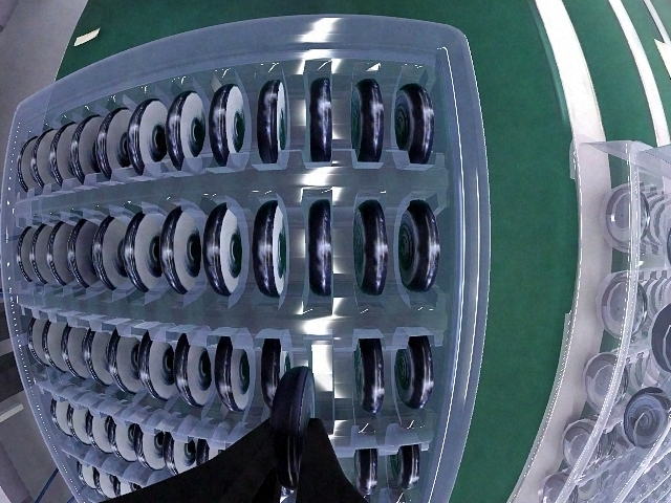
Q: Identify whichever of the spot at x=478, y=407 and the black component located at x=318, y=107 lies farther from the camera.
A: The spot at x=478, y=407 is deeper.
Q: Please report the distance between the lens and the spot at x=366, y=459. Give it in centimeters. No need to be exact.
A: That's 11 cm.
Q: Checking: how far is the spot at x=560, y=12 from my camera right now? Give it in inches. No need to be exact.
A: Roughly 5 in.
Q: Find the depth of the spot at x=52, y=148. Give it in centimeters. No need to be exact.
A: About 9 cm from the camera.
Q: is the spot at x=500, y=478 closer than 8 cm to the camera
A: Nope
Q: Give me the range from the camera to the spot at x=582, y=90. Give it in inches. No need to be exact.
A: Around 5 in.
